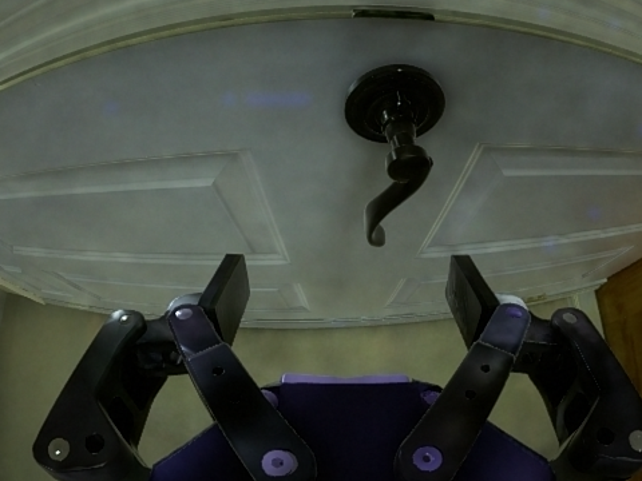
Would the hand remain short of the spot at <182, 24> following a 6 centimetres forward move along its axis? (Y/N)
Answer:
N
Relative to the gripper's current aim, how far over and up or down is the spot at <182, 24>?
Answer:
left by 8.4 centimetres / up by 11.2 centimetres
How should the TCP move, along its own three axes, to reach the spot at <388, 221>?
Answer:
right by 4.7 centimetres / down by 6.5 centimetres / forward by 19.0 centimetres
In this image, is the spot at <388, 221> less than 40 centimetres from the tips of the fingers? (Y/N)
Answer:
Y
